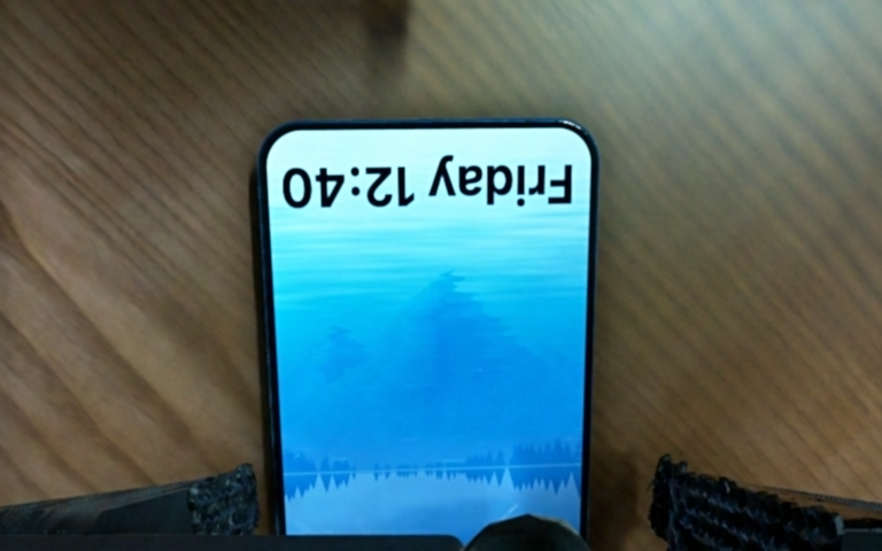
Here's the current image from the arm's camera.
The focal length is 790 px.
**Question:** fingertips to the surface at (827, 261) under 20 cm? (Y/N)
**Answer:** Y.

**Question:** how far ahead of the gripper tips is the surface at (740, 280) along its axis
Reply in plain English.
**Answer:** The surface at (740, 280) lies ahead of the gripper tips, along the gripper axis, by 1.4 cm.

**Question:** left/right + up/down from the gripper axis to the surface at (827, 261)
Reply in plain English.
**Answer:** The sideways and vertical offset from the gripper's axis to the surface at (827, 261) is 8.9 cm to the right and 5.3 cm up.

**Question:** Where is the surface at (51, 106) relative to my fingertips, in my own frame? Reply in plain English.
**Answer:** The hand-frame displacement from the fingertips to the surface at (51, 106) is 9.1 cm to the left, 8.9 cm up and 1.1 cm forward.

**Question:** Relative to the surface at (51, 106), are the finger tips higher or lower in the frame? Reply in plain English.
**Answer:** The finger tips are lower in the frame.

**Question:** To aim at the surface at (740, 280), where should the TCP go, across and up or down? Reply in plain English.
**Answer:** The alignment correction needed for the surface at (740, 280) in the gripper's own frame is 6.8 cm to the right and 4.9 cm up.

